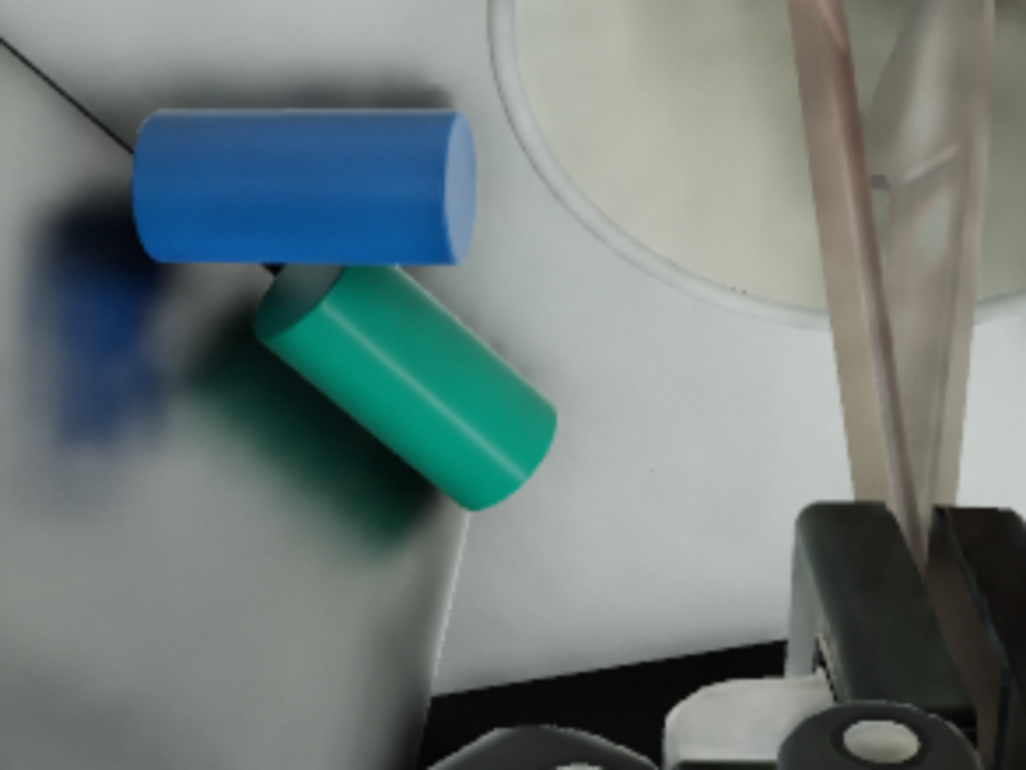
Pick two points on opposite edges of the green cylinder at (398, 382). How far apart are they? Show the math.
Physical size: about 2.9 cm
Edges: (362, 426), (454, 315)
Size in pixels = sqrt((454 - 362)^2 + (426 - 315)^2) = 144 px
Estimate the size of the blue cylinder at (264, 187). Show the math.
Physical size: about 6.5 cm
Edges: (129, 187), (476, 187)
Size in pixels = 476 - 129 = 347 px
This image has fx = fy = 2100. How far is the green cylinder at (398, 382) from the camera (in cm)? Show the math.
Distance from the camera = focal length * physical size / size in pixels = 2100 * 2.9 / 144 = 42.3 cm
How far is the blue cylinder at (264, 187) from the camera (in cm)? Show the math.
Distance from the camera = focal length * physical size / size in pixels = 2100 * 6.5 / 347 = 39.3 cm
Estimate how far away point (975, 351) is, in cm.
42.4
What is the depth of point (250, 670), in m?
0.38
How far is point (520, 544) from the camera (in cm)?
48.5
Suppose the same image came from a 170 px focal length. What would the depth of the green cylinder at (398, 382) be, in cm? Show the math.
Distance from the camera = focal length * physical size / size in pixels = 170 * 2.9 / 144 = 3.4 cm
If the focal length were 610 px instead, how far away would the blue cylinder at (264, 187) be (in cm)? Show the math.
Distance from the camera = focal length * physical size / size in pixels = 610 * 6.5 / 347 = 11.4 cm
